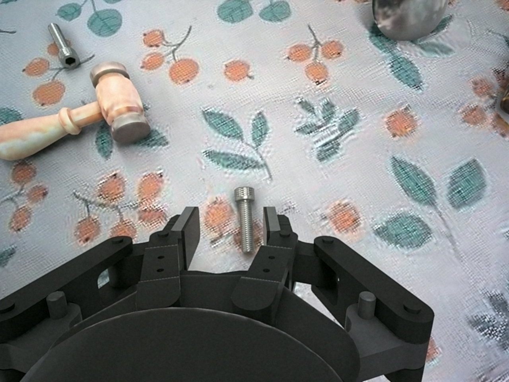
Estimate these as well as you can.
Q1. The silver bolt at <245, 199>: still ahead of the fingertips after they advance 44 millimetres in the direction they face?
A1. Yes.

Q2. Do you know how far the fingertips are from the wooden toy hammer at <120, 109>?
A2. 140 millimetres.

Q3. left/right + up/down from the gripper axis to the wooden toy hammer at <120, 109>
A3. The alignment correction needed for the wooden toy hammer at <120, 109> in the gripper's frame is 91 millimetres left and 60 millimetres up.

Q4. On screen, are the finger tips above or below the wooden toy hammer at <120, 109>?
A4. The finger tips appear below the wooden toy hammer at <120, 109> in the picture.

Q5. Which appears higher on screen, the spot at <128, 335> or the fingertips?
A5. In the picture, the fingertips appear higher than the spot at <128, 335>.

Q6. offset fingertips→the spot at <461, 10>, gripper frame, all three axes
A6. The move is 211 millimetres right, 147 millimetres up and 174 millimetres forward.

